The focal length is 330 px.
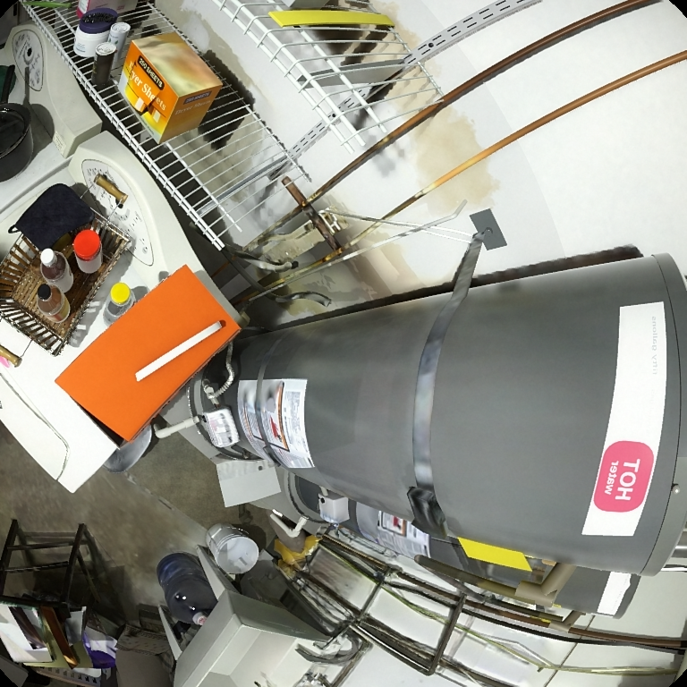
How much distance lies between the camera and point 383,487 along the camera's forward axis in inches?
19.32

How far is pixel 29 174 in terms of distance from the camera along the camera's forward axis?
49.1 cm

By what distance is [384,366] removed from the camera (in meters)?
0.502

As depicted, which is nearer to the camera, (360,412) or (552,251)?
(360,412)

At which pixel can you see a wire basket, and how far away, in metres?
[71,318], 0.589 metres

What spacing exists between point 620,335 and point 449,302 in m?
0.277

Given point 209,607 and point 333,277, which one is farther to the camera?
point 209,607

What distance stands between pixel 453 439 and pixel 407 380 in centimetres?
11.2

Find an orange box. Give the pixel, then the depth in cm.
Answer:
(165, 93), 37.6 cm

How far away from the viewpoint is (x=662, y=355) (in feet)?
0.673

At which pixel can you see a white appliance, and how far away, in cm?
[13, 412], 49.9 cm

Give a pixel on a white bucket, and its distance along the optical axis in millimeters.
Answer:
[221, 539], 1426 millimeters

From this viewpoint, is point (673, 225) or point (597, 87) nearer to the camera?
point (597, 87)

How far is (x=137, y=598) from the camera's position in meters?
1.201

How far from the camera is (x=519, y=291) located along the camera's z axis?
407 mm

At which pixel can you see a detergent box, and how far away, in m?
(127,350), 0.454 m

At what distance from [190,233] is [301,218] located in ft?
2.196

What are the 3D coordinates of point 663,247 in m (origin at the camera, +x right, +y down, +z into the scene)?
(0.600, -0.180, 0.382)

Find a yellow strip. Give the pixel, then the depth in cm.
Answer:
(327, 15), 26.1 cm

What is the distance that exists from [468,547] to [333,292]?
2.749 feet

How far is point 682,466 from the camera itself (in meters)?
0.164

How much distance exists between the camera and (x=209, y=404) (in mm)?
1159

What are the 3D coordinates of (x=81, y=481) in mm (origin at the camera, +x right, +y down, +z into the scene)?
(-675, 356, 597)
